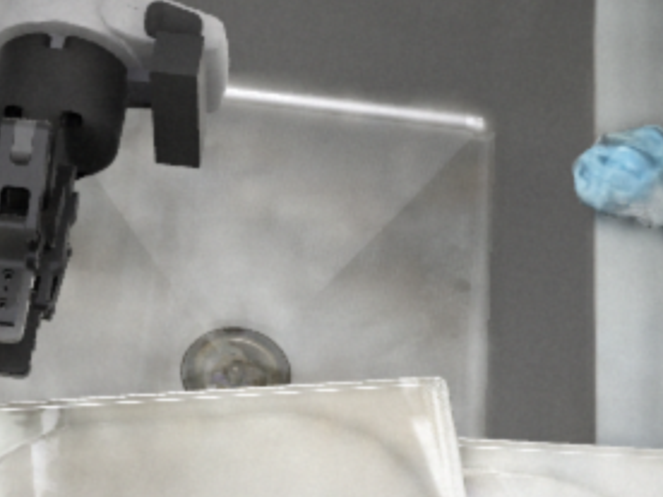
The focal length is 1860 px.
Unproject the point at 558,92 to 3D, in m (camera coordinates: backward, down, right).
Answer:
(-1.214, -0.099, 0.143)

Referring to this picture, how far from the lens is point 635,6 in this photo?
3.764ft

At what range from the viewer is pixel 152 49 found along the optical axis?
3.209 ft

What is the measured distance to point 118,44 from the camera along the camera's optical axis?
3.202 feet

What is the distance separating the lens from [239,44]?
1379 millimetres

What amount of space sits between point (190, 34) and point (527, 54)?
1.430 ft

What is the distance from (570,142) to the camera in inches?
45.24

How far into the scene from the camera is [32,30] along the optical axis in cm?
97.1

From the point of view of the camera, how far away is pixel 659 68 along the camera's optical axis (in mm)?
1119

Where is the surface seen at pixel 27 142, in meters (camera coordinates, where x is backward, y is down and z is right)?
(-0.903, -0.052, -0.148)

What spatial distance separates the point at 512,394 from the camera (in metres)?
1.206

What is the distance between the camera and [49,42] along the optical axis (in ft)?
3.179

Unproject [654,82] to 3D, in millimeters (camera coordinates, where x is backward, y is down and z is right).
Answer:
(-1112, -96, 186)
